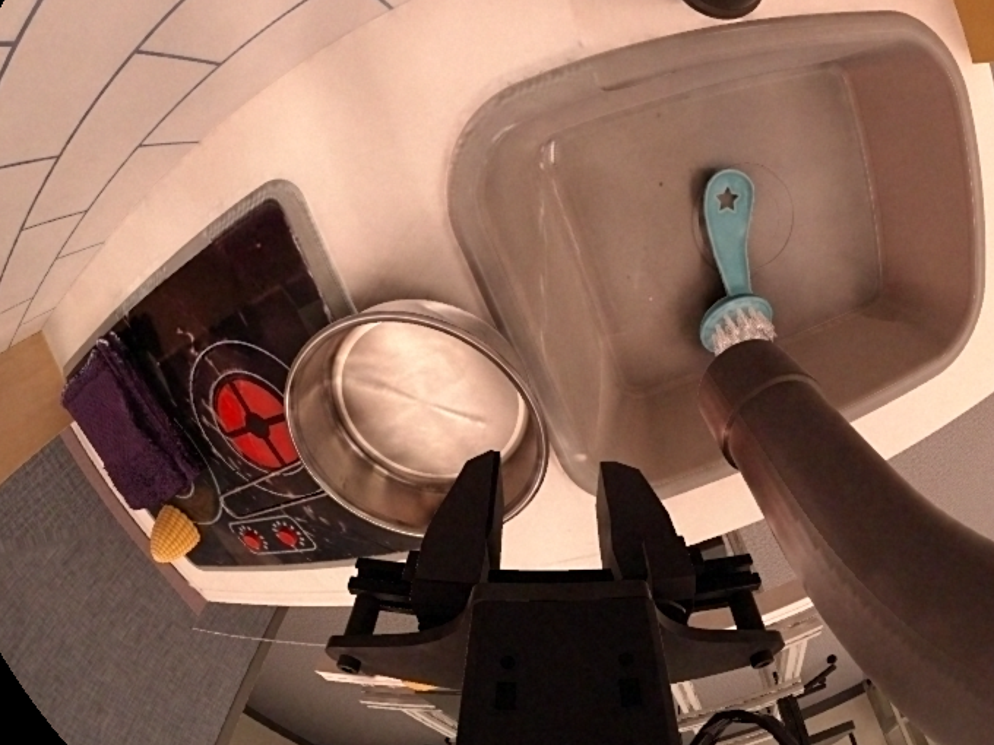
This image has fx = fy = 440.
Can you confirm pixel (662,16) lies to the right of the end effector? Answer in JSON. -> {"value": true}
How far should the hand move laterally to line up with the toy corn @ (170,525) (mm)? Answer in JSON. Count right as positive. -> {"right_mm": -257}
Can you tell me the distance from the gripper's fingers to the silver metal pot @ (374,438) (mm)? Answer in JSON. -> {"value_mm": 90}
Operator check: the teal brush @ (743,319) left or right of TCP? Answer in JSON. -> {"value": "right"}
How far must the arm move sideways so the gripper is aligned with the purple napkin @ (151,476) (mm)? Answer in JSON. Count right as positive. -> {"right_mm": -233}
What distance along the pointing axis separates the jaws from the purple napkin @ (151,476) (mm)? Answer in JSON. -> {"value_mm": 22}
